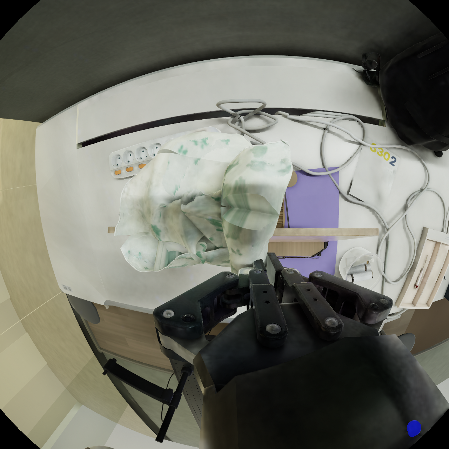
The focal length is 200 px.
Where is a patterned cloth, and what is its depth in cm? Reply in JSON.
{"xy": [229, 198], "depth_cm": 14.7}
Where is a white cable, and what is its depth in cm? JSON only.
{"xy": [323, 139], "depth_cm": 40.4}
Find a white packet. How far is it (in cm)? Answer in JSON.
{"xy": [367, 189], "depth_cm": 41.3}
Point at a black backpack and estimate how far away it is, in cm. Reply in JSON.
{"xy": [416, 122], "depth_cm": 27.4}
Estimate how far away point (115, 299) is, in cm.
63.0
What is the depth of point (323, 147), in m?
0.408
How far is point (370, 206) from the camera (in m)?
0.409
